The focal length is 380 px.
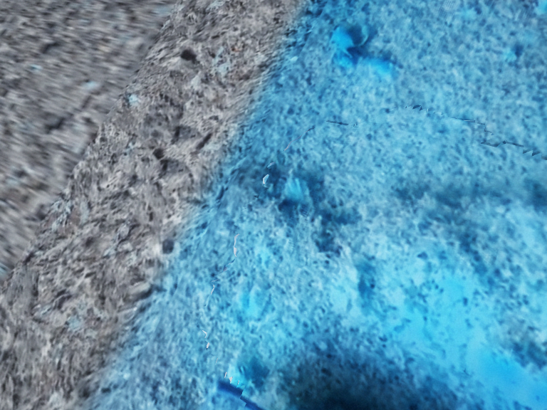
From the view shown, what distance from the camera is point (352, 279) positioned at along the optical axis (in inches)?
10.09

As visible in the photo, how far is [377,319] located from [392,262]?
1.49 inches

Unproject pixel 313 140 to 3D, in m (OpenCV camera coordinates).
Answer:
(0.033, -0.052, 0.312)

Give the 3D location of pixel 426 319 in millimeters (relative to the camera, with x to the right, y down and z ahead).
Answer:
(93, 70, 234)

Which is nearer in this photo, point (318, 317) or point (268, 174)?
point (318, 317)

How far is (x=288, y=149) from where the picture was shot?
0.317m

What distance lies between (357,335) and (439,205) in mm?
102

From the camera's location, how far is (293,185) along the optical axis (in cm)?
30.1

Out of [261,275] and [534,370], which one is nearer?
[534,370]

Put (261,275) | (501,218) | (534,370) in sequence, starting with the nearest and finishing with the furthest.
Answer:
(534,370)
(501,218)
(261,275)

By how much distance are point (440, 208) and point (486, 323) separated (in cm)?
7.5

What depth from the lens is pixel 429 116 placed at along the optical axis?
0.293 meters

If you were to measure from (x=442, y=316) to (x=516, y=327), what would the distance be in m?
0.038

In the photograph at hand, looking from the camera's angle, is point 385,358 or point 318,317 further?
point 318,317

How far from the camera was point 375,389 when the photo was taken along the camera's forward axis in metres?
0.233

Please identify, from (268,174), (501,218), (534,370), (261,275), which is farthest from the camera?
(268,174)

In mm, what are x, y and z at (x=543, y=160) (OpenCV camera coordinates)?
(180, -30, 257)

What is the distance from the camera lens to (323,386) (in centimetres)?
24.2

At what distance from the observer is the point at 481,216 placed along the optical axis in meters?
0.246

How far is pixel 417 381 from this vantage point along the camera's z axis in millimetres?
227

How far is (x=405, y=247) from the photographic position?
0.824ft

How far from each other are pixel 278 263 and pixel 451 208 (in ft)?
0.405
